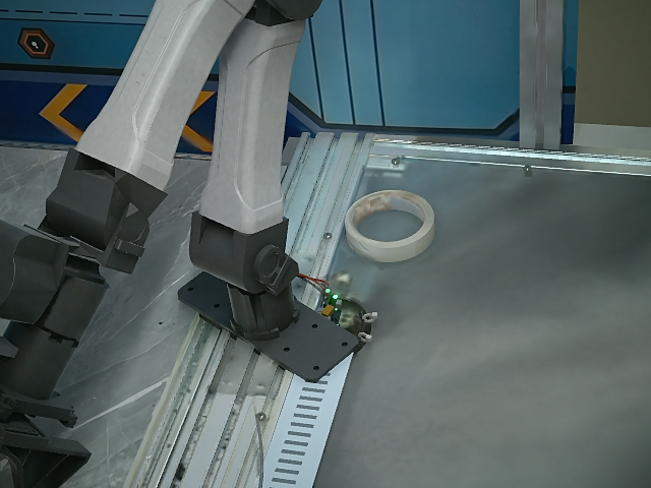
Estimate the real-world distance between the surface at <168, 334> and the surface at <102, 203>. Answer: Estimated: 31.9 cm.
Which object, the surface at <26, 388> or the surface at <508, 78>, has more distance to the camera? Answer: I'd go with the surface at <508, 78>.
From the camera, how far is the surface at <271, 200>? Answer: About 117.5 cm.
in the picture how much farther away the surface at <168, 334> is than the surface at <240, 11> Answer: Just about 25.3 cm.
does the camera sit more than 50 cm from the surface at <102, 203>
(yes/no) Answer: Yes
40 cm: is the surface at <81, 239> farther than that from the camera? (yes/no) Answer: Yes
